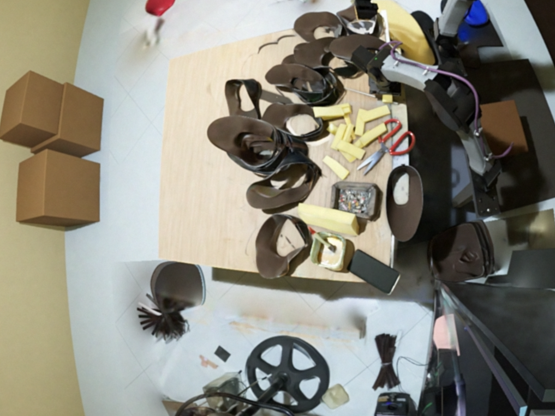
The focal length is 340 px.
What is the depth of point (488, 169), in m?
0.748
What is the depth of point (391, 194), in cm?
99.6
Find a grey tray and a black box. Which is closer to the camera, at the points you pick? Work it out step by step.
Grey tray: pixel (370, 204), depth ≈ 99.1 cm
Black box: pixel (387, 410), depth ≈ 120.9 cm
Compare the depths: 99.1 < 120.9
Closer: grey tray
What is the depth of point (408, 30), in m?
1.476
